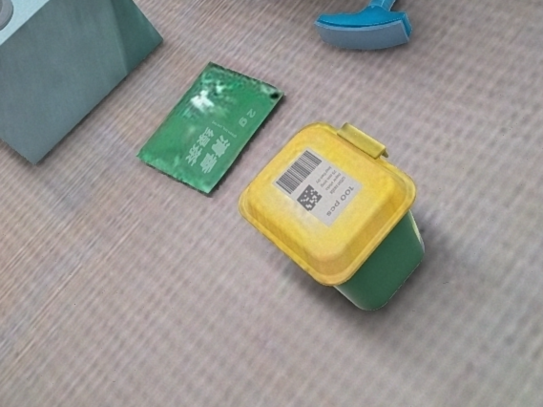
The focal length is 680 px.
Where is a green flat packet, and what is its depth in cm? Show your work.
Position in the image: (204, 142)
Opposite edges: (171, 175), (249, 76)
Apparent span = √((249 − 171)² + (175 − 76)²) = 126 px
Actual span ≈ 10.0 cm
Distance = focal length × actual span / apparent span = 680 × 10.0 / 126 = 54.0 cm
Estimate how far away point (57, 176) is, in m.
0.574
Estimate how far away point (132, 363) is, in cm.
44.2
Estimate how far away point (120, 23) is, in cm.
57.9
